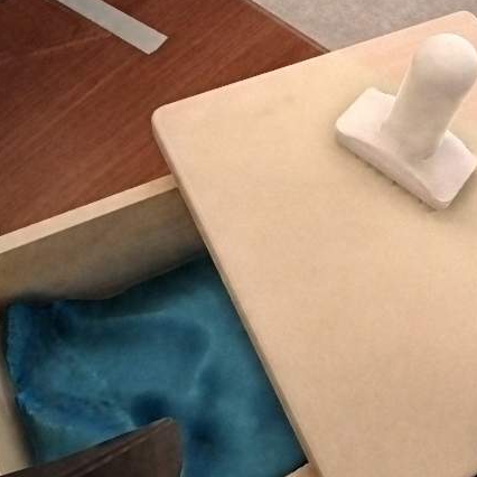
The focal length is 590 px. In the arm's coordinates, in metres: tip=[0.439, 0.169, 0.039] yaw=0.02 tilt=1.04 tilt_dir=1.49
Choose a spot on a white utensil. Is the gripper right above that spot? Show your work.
White utensil: pixel (401, 145)
Spot straight below the gripper: (283, 475)
Offset right in the image ≈ 0.029 m
Offset up in the image ≈ 0.092 m
Image right, in the arm's axes = (cos(yaw), sin(yaw)) = (cos(0.02), sin(0.02)) = (1.000, 0.020)
Image up, in the arm's axes = (-sin(yaw), cos(yaw)) = (-0.020, 1.000)
Move = offset right × image right + offset up × image up = 0.029 × (1.000, 0.020) + 0.092 × (-0.020, 1.000) = (0.027, 0.093) m
Target = tip + move = (0.439, 0.169) + (0.027, 0.093) = (0.466, 0.262) m
Length of the move = √(0.027² + 0.093²) = 0.097 m
Lined up (within 0.02 m)? 0.097 ≥ 0.02, so no
